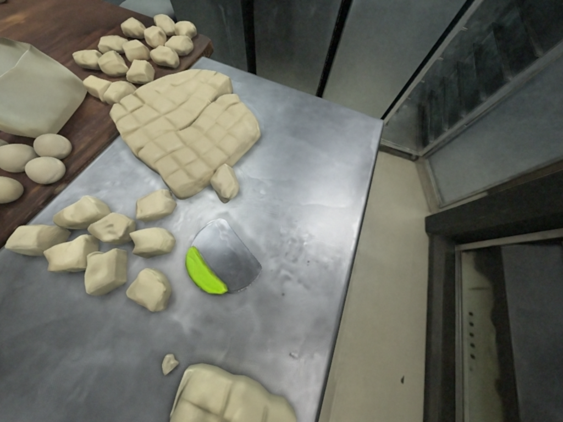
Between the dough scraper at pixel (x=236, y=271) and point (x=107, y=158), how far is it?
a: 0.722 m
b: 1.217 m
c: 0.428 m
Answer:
c
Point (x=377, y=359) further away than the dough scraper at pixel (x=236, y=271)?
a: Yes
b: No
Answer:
a
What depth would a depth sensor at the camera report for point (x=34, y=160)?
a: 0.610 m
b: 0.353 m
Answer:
b
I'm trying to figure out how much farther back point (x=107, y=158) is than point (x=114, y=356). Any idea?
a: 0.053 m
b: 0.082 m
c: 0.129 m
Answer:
c
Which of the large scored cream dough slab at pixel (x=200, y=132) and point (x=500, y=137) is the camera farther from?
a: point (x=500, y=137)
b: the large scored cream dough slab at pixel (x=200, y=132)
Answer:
a
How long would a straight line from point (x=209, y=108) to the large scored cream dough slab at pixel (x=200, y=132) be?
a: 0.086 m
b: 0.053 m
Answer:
a
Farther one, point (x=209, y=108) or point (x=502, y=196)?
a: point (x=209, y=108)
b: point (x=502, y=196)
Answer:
b
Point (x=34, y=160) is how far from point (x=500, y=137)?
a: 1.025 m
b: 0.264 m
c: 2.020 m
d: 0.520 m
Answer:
c
